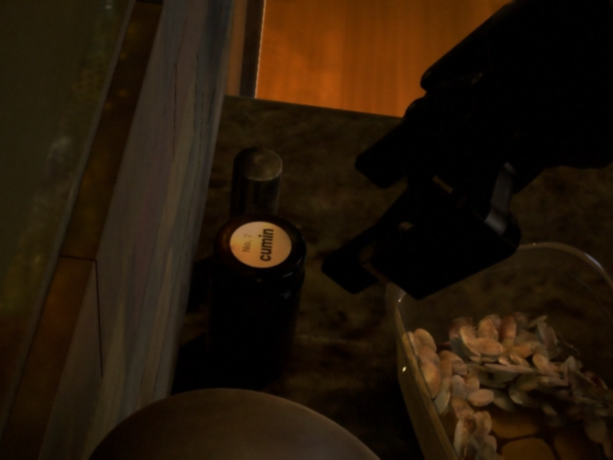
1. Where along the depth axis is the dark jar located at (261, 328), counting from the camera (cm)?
53.3 centimetres.
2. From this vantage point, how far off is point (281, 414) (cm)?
23.2 centimetres.
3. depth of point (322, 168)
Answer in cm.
69.2 centimetres.
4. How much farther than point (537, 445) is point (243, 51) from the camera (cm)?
79.2 centimetres.
